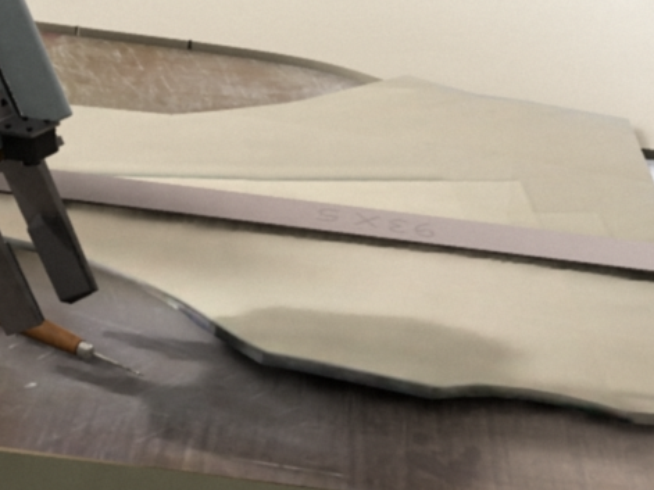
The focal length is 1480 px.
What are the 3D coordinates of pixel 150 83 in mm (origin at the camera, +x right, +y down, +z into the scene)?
(-157, -144, 1315)

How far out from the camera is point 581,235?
1.11 metres

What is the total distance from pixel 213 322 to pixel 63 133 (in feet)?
1.01

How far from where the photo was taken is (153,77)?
4.369 feet

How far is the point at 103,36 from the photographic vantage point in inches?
55.15

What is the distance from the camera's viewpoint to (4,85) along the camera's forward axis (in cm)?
86.3

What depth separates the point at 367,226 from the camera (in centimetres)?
107.8

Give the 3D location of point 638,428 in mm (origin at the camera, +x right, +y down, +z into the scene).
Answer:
(188, 111, 904)

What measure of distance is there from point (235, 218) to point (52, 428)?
0.29 m

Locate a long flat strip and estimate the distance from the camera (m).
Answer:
[278, 215], 1.076 m

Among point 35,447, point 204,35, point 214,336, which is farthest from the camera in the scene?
point 204,35

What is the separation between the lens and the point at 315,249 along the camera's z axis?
105.2 cm

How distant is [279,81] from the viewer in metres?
1.36

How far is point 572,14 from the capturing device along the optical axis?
162.5cm

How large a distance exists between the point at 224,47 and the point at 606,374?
23.70 inches

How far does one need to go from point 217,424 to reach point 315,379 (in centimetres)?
8.4

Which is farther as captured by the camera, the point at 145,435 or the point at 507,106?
the point at 507,106

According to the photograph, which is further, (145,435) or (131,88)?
(131,88)

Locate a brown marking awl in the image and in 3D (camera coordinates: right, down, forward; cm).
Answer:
(42,333), at (-17.3, 5.4, 88.9)
